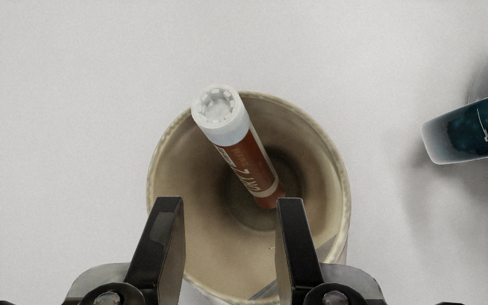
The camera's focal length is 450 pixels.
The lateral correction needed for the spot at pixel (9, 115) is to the left.
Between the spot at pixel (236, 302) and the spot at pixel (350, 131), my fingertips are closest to the spot at pixel (236, 302).
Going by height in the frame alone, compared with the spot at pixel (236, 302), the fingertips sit higher.
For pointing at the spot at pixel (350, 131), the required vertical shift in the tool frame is down.
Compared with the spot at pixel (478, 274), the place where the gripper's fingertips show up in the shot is higher.
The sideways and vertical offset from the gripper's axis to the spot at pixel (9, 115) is 150 mm to the left and 27 mm down.
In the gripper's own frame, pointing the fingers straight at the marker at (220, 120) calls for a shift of 4 mm to the left and 15 mm up.
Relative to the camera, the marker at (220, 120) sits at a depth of 162 mm.
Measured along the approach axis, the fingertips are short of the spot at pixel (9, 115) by 171 mm.
